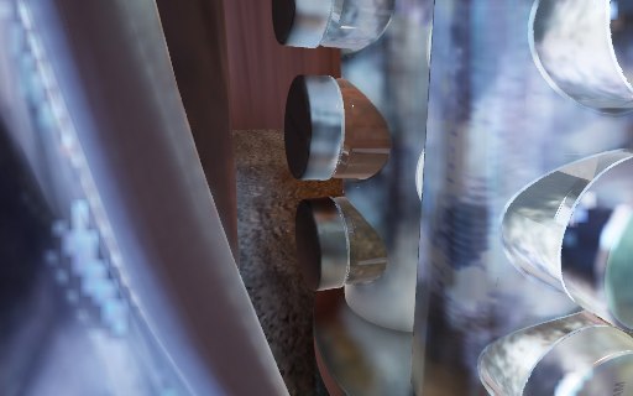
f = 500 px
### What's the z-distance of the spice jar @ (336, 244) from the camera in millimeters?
223mm.

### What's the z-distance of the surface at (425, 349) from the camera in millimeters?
194mm.

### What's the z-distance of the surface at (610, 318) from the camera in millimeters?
123mm.

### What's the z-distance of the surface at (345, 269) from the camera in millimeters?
227mm.

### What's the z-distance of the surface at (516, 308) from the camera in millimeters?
160mm.

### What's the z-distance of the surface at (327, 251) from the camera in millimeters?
222mm.

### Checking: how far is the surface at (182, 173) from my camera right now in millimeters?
Approximately 113mm.

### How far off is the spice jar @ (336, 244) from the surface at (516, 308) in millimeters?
Straight line: 84mm.

